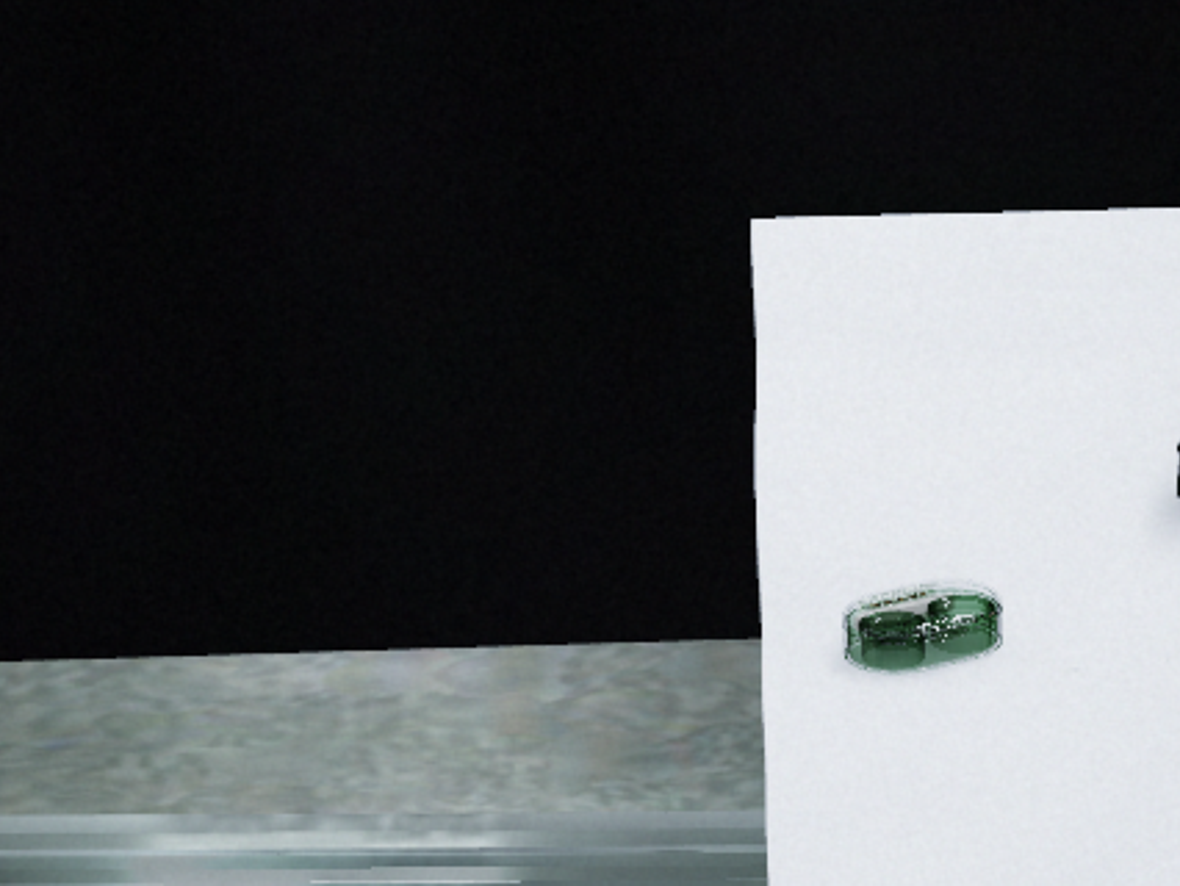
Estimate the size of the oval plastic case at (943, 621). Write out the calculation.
Physical size ≈ 6.0 cm
Edges: (845, 643), (1002, 608)
Apparent size = sqrt((1002 - 845)^2 + (643 - 608)^2) = 161 px
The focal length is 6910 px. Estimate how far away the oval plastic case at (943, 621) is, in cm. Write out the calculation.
Depth = focal length * physical size / apparent size = 6910 * 6.0 / 161 = 257.5 cm
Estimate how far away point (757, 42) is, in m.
3.828
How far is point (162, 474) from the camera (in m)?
3.918
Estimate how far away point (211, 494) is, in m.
3.920
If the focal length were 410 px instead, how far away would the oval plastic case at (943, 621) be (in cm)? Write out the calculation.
Depth = focal length * physical size / apparent size = 410 * 6.0 / 161 = 15.3 cm
